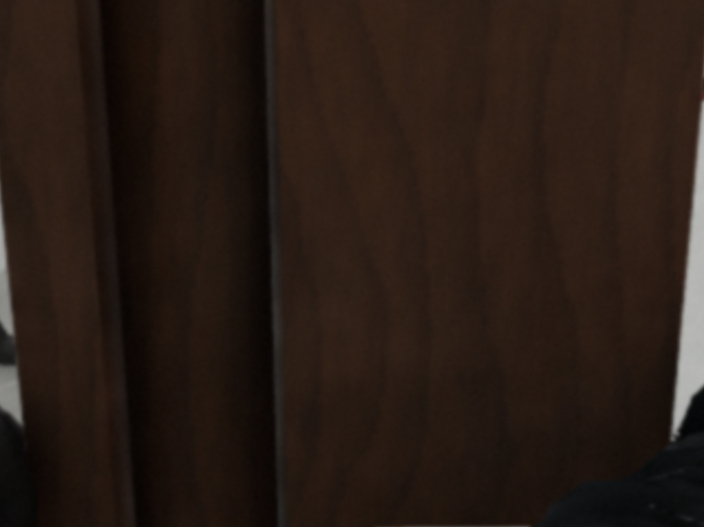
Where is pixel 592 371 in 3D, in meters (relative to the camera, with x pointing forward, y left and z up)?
(0.123, -0.019, -0.008)

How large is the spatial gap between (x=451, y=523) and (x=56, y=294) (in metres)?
0.04

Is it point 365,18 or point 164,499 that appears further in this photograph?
point 164,499

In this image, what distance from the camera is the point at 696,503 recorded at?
0.08 m

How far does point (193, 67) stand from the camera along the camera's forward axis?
117mm

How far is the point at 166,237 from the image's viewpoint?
0.405 feet

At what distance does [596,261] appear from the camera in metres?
0.12

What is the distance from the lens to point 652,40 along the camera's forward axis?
11.2 centimetres

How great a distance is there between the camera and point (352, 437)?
0.13 metres

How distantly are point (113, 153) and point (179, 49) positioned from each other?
1.0cm

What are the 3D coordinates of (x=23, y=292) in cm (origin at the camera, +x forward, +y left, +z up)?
(12.0, 2.5, -0.2)

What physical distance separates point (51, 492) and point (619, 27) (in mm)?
59

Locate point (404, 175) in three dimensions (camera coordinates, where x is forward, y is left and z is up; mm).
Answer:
(116, -4, 7)

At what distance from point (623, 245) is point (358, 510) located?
0.03 metres

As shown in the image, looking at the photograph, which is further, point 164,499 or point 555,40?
point 164,499

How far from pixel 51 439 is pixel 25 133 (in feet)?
0.09

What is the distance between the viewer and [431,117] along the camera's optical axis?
11.4 cm

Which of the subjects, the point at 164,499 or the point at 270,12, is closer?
the point at 270,12

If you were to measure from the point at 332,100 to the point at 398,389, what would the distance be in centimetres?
2.5

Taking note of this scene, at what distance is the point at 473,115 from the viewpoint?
11.4 cm

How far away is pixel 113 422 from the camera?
0.412 feet
